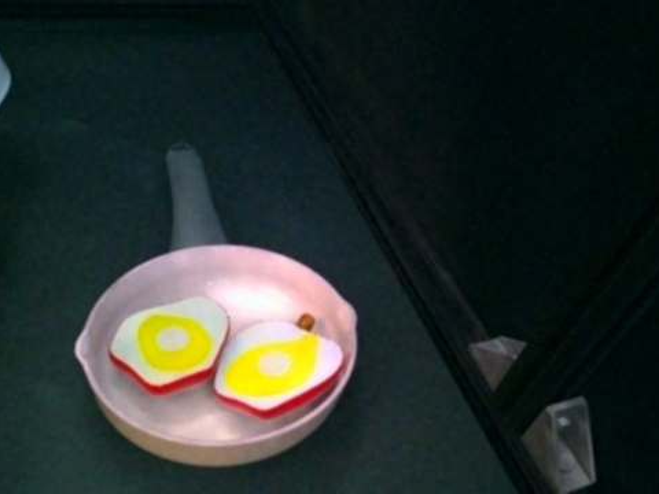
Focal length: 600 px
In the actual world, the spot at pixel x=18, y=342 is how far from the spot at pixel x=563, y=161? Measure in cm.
25.5
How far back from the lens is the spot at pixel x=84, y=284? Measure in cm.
30.7
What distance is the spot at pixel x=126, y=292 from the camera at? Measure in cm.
28.2
